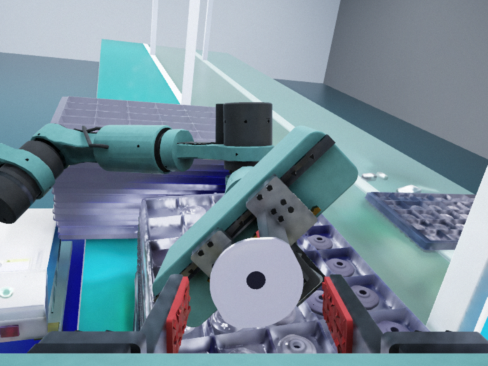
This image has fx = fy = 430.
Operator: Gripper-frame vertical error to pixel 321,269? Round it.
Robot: 13 cm down
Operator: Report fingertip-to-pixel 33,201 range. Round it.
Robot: 45 cm
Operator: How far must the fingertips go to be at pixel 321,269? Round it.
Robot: 42 cm
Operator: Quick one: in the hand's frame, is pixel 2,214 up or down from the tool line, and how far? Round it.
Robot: 4 cm down
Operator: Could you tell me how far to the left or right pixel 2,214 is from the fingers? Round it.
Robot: 30 cm to the left
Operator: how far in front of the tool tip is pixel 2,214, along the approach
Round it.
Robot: 33 cm
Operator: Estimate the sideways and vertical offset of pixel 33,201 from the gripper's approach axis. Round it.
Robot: 27 cm to the left, then 3 cm down
